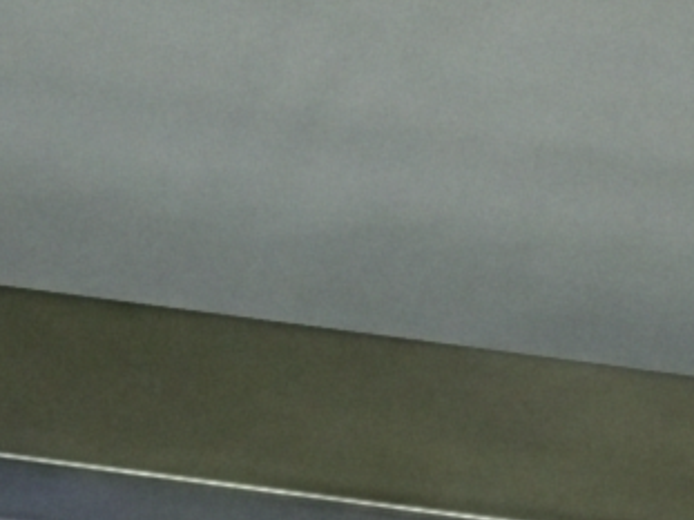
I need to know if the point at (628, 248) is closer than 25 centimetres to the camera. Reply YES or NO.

NO

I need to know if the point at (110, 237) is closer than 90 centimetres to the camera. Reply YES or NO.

YES

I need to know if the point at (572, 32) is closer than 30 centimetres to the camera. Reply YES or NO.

NO

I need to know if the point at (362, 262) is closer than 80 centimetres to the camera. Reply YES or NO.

YES

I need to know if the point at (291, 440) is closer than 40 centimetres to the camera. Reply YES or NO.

NO

